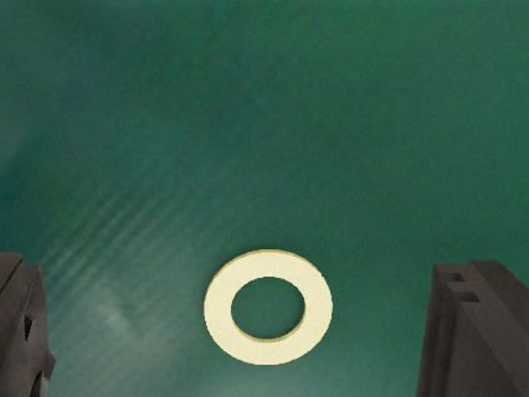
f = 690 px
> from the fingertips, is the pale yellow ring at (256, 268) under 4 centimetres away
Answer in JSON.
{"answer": false}
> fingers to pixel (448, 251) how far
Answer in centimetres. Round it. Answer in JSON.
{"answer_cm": 6}
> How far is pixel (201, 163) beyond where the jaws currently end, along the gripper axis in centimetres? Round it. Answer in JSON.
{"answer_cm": 5}
